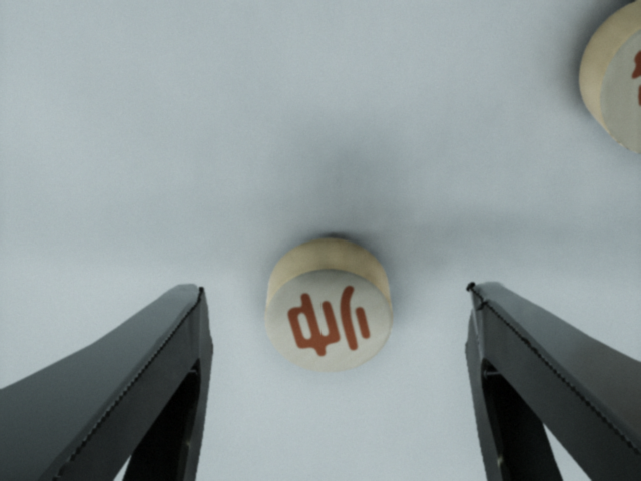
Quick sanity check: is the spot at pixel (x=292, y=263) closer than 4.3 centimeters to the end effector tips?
yes
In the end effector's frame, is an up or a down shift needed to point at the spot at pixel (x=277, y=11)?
up
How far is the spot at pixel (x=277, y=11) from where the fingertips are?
roughly 5.3 centimeters
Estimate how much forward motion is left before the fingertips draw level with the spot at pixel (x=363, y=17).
roughly 3.1 centimeters
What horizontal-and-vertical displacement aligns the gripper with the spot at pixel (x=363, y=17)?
right by 0.4 centimeters / up by 4.0 centimeters
